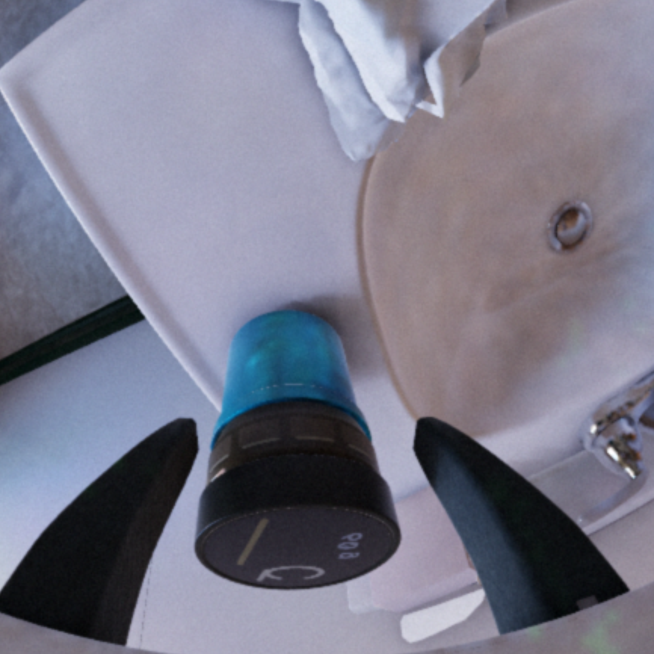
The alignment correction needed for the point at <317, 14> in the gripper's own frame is 0 inches to the right and 6 inches up.
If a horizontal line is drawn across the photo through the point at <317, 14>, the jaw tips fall below it.
